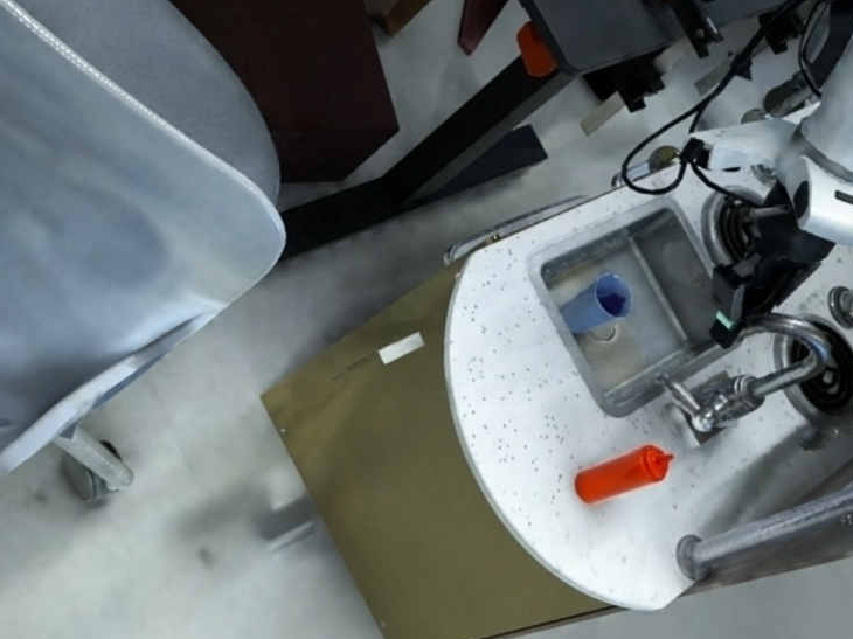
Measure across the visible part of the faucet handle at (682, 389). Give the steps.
Actual size ≈ 7.6 cm
Edges: (663, 370), (717, 425)
Size in the image = sqrt((717 - 663)^2 + (425 - 370)^2) = 77 px
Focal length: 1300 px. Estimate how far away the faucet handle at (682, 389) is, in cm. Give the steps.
Depth = focal length * actual size / size in the image = 1300 * 7.6 / 77 = 128.3 cm
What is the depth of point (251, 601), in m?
1.613
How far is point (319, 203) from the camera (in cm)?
179.8
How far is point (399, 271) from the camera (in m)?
1.912
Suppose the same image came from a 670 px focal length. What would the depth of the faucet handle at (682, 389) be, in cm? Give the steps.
Depth = focal length * actual size / size in the image = 670 * 7.6 / 77 = 66.1 cm
